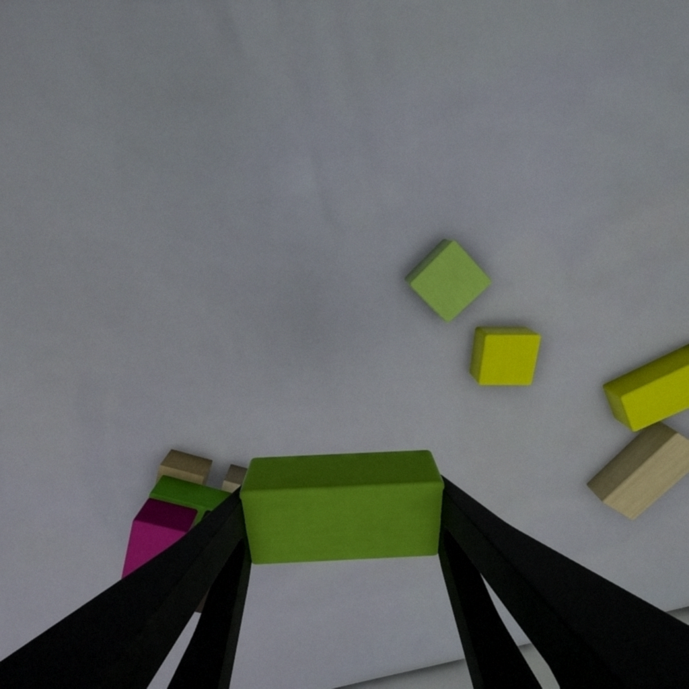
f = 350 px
What does the long light green block at pixel (388, 519) measure across? Tell me briefly.
Answer:
About 1.2 inches across.
What is the distance between the camera and the plain wooden block at pixel (620, 487)? Tell me briefly.
Answer:
About 8.2 inches.
Wider than 0.5 inches? I mean the small light green block at pixel (442, 286).
Answer:
yes
Guess how far the small light green block at pixel (442, 286) is from the lens. Tell me briefly.
Answer:
It's roughly 6.5 inches from the lens.
Is it the small yellow block at pixel (517, 364) or the long light green block at pixel (388, 519) that's farther from the camera? Tell me briefly.
Answer:
The farther one is the small yellow block.
